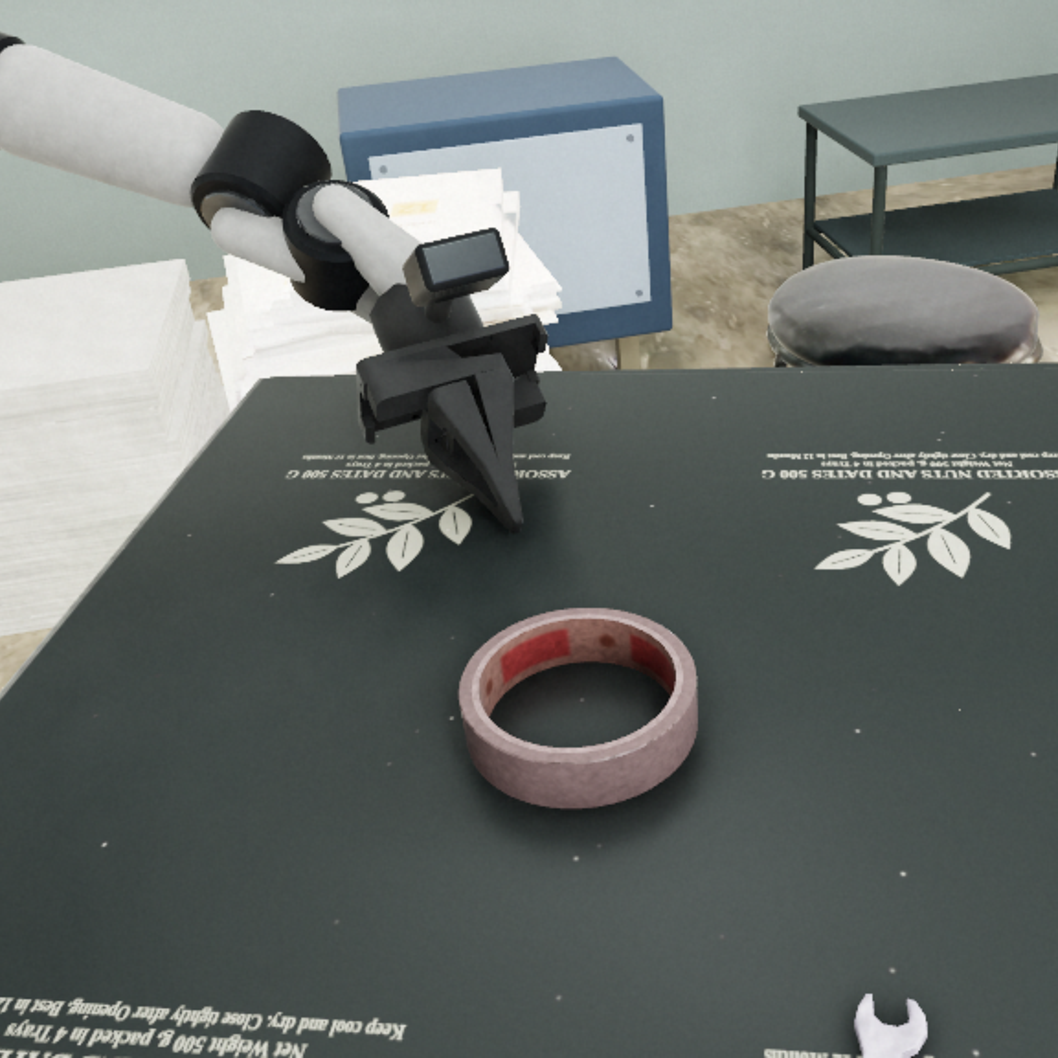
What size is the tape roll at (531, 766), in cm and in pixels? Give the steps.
True span ≈ 9.2 cm
Edges: (461, 708), (697, 708)
Span in the image = 697 − 461 = 236 px
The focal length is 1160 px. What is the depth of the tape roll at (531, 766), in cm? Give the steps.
Depth = focal length × true span / span in the image = 1160 × 9.2 / 236 = 45.2 cm
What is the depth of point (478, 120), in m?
2.30
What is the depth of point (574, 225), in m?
2.45
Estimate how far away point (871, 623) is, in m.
0.52
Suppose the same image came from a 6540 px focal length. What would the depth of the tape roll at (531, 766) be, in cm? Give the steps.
Depth = focal length × true span / span in the image = 6540 × 9.2 / 236 = 254.9 cm
